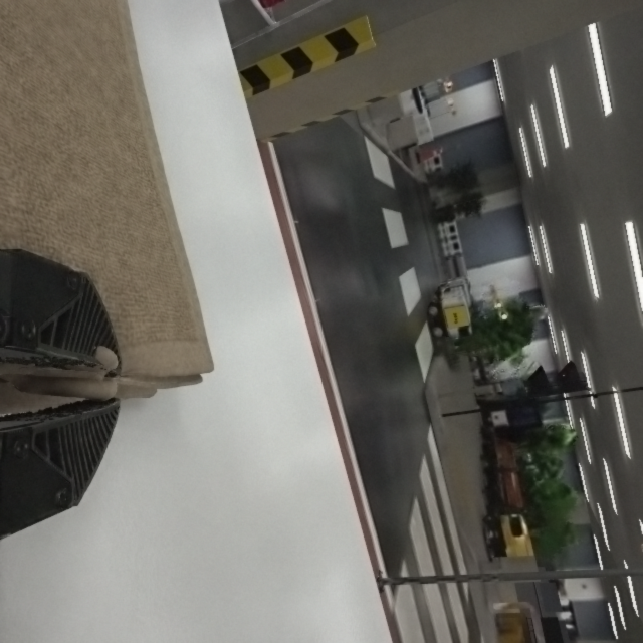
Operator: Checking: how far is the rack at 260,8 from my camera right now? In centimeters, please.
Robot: Approximately 178.5 centimeters.
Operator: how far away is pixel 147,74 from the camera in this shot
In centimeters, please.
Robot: Around 36.0 centimeters.
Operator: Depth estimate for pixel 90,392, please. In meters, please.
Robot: Around 0.175 meters.
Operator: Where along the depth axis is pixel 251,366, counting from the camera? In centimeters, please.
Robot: Maybe 41.5 centimeters.
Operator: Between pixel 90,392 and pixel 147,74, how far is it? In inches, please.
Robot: That's roughly 11.0 inches.
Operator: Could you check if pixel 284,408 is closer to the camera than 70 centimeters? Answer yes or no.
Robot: yes
